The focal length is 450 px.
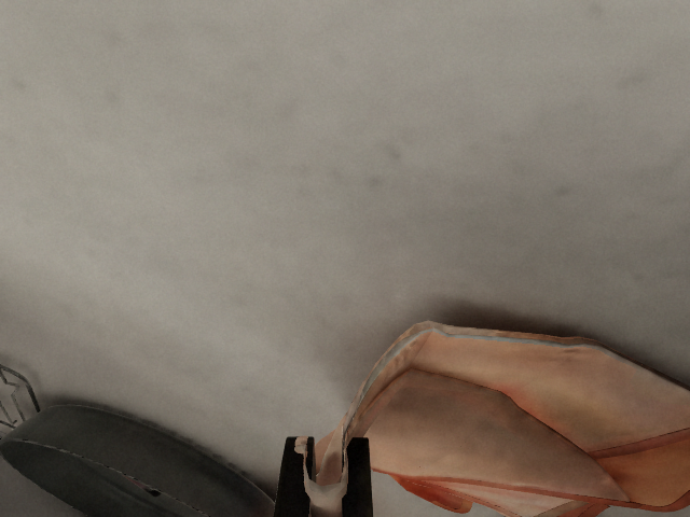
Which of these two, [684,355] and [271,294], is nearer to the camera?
[684,355]

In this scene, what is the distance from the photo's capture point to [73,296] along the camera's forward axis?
21.7 centimetres

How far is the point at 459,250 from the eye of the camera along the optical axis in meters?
0.127

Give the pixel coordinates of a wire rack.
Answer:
(21, 377)

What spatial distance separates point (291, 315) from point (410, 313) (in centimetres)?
4.8

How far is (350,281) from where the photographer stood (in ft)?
0.491

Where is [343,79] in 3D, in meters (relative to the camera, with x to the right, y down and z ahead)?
(0.000, -0.042, 0.104)

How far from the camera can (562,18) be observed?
83 millimetres

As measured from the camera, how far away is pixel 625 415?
0.142 metres

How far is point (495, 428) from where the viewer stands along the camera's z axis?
167 mm

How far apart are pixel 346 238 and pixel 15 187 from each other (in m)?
0.133

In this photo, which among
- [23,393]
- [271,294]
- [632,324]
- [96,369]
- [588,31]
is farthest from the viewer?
[23,393]

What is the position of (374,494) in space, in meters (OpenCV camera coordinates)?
(0.018, 0.145, 0.273)

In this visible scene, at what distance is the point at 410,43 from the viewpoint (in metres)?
0.094

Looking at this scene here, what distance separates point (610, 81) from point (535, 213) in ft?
0.112

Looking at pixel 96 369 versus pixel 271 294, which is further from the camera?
pixel 96 369

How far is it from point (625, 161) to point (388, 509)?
0.262 m

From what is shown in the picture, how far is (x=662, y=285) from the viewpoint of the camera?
0.377ft
